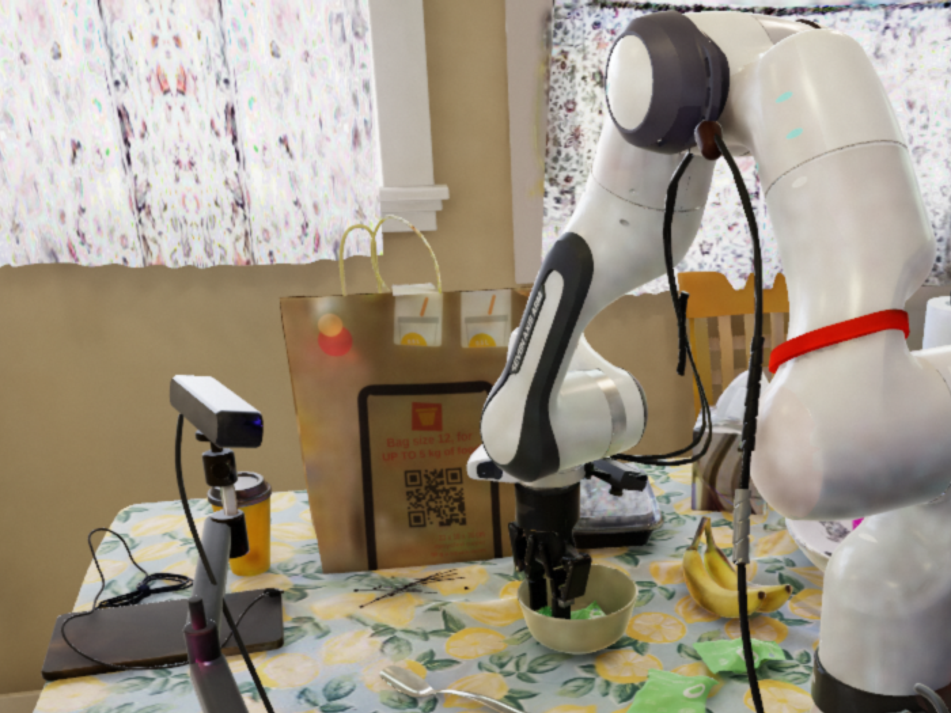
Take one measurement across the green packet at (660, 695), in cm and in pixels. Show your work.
Actual span ≈ 7.9 cm
Edge pixels: (636, 692), (706, 703)
Apparent span = √((706 - 636)² + (703 - 692)²) = 71 px
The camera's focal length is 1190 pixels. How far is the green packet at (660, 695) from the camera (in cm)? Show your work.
Depth = focal length × actual span / apparent span = 1190 × 7.9 / 71 = 132.4 cm
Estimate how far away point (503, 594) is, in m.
1.558
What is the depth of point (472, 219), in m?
2.316
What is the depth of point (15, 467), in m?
2.307
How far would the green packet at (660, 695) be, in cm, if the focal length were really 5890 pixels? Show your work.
Depth = focal length × actual span / apparent span = 5890 × 7.9 / 71 = 655.4 cm
